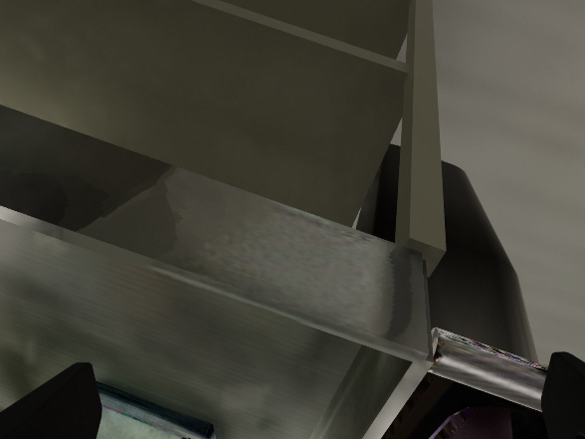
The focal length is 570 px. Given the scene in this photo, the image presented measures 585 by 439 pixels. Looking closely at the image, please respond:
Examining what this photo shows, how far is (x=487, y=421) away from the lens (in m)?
0.72

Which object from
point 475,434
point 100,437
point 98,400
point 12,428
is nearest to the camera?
point 12,428

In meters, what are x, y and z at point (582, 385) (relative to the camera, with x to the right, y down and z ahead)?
(0.049, 0.028, 0.095)

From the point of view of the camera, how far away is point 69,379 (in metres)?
0.10

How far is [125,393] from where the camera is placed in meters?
0.50

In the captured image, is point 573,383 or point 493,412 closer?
point 573,383

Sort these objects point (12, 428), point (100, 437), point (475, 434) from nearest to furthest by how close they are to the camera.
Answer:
1. point (12, 428)
2. point (100, 437)
3. point (475, 434)

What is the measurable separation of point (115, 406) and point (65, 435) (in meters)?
0.43

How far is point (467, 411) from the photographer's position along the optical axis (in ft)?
2.37

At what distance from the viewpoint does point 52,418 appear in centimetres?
9.8

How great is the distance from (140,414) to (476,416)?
0.43m

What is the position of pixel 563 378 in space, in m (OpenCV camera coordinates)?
(0.049, 0.029, 0.103)

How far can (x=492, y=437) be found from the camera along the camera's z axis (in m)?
0.70

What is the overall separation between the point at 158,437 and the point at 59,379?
1.410 feet

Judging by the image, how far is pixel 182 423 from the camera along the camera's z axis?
0.49 meters

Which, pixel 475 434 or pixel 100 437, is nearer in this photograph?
pixel 100 437

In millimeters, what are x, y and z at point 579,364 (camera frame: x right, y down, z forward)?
(51, 26, 100)

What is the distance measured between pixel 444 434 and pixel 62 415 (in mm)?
667

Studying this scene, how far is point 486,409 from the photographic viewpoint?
73.1 cm

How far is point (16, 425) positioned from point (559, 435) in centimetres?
9.3

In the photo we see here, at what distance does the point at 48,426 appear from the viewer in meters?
0.10

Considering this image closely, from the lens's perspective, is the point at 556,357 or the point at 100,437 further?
the point at 100,437

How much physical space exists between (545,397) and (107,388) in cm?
45.2
